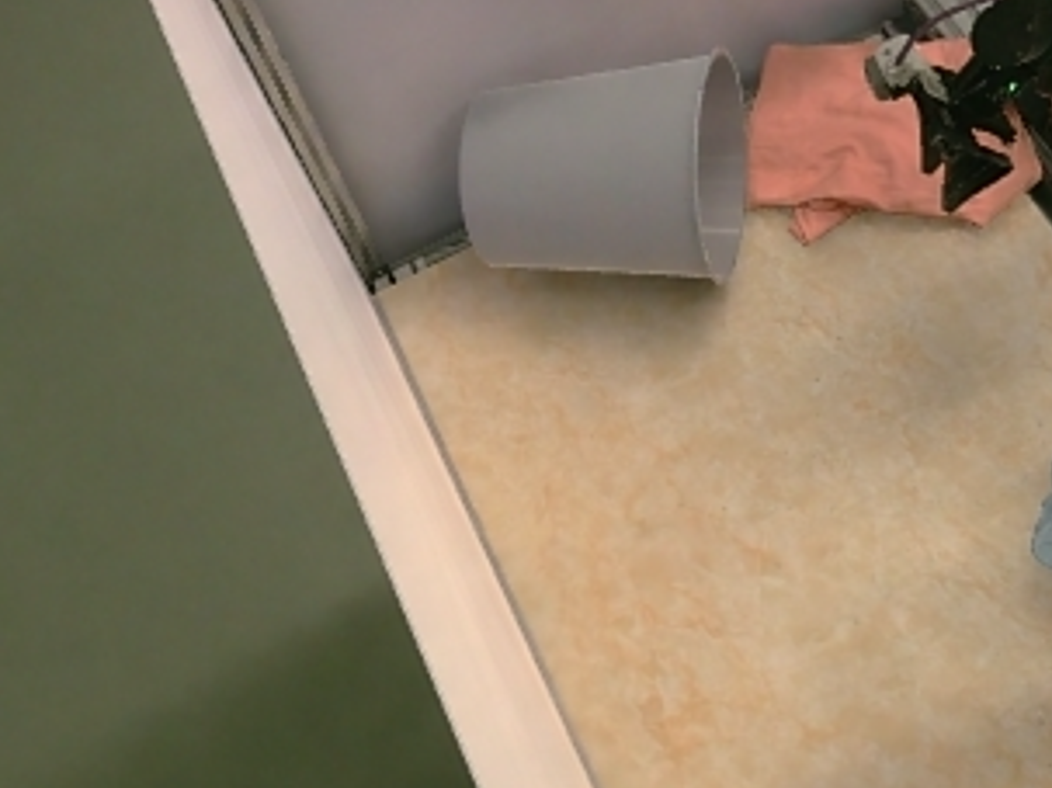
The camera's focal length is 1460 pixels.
the grey trash bin camera distance	5.1 feet
width (the grey trash bin)	0.7 feet
